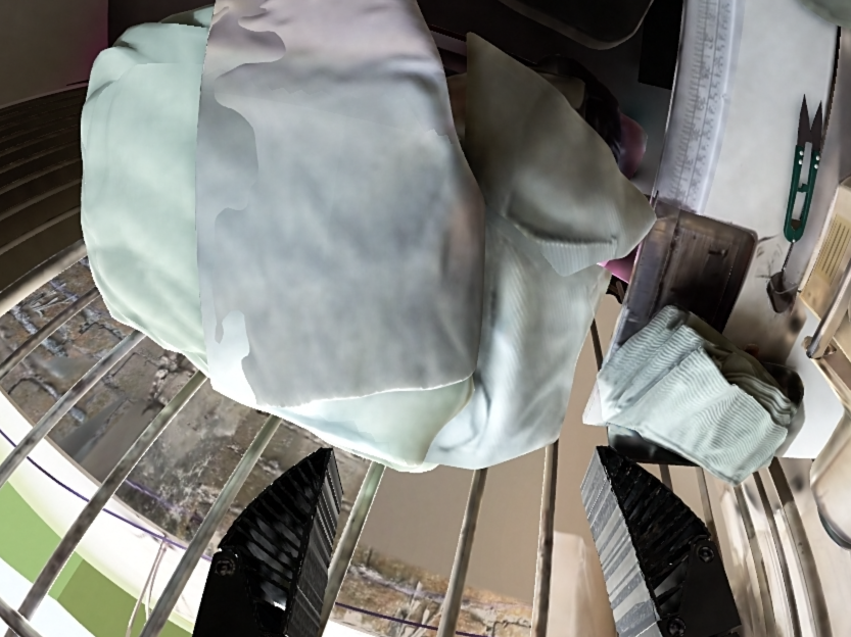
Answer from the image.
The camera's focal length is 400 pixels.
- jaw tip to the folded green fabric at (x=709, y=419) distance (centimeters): 27.6
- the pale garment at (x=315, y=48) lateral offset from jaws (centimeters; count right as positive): -6.5
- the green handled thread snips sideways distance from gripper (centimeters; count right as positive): +30.0
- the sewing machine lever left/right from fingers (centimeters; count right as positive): +29.6
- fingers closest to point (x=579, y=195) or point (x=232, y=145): point (x=579, y=195)
